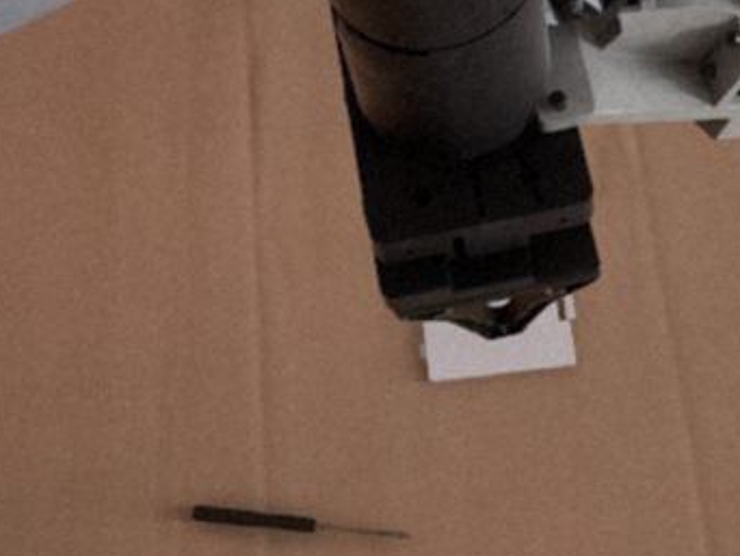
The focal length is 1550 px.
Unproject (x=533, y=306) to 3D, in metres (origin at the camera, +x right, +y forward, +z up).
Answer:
(0.052, 0.492, -0.009)

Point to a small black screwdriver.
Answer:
[301,522]

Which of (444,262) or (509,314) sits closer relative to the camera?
(444,262)

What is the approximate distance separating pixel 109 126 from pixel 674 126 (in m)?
0.252

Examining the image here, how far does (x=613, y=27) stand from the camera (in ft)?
1.452

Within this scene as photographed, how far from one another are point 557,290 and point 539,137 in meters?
0.050

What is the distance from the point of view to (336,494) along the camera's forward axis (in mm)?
619

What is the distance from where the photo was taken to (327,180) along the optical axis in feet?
2.233

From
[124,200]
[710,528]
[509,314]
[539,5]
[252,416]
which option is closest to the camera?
[539,5]

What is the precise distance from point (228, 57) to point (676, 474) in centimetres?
27.9

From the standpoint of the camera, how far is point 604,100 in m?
0.437

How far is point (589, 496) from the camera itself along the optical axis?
0.607 metres

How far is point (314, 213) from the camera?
0.674 meters

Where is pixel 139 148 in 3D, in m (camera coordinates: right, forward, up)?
(-0.103, 0.698, 0.058)

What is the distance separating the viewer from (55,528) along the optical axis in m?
0.626

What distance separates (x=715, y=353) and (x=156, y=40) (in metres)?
0.294

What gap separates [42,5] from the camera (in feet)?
0.895

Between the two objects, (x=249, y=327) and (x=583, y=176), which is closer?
(x=583, y=176)
